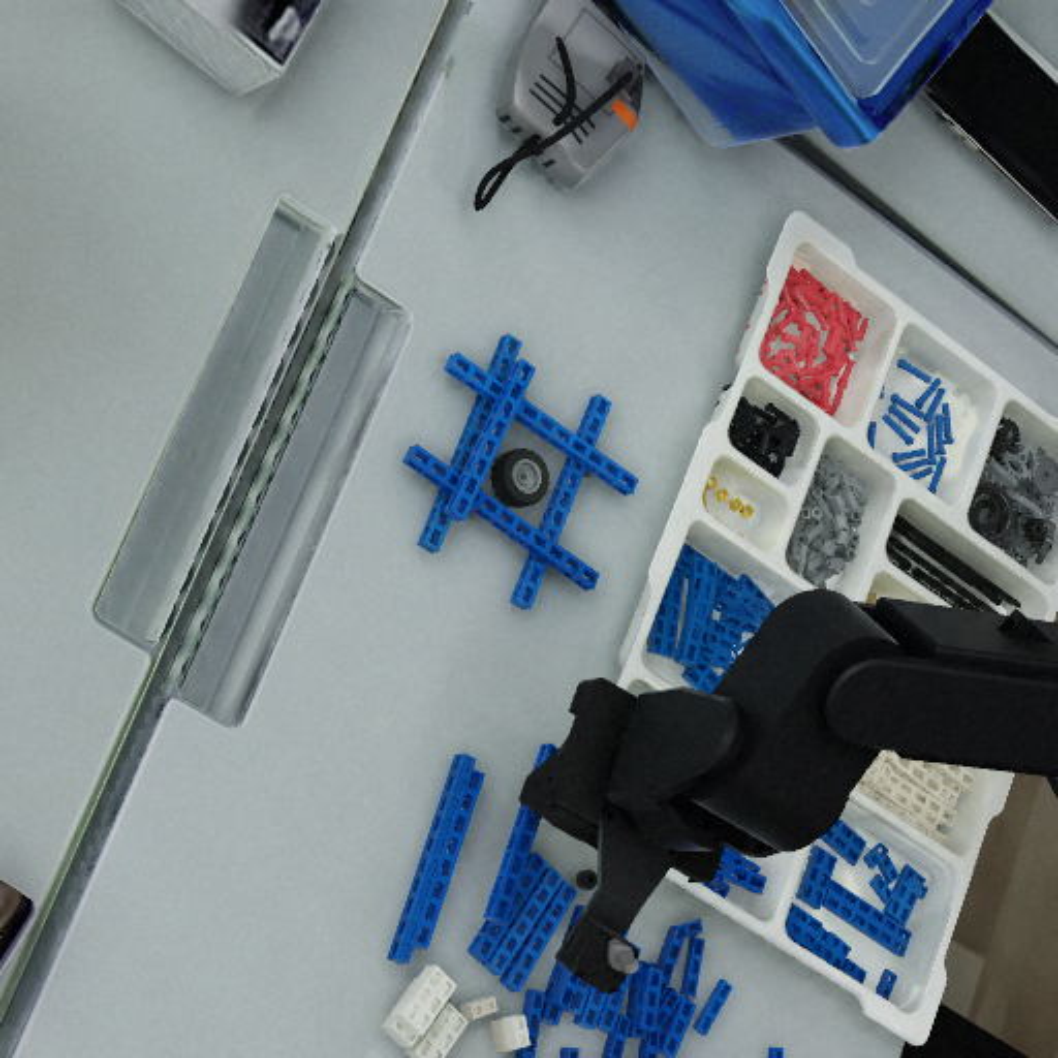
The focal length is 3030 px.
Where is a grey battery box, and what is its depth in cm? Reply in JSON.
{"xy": [527, 71], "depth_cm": 160.4}
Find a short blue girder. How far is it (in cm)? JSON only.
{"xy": [672, 1038], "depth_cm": 158.9}
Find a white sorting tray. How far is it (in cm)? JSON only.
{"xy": [928, 350], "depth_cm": 175.0}
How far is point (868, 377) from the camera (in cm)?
171.3
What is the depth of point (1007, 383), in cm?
176.6
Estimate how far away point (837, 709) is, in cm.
134.3
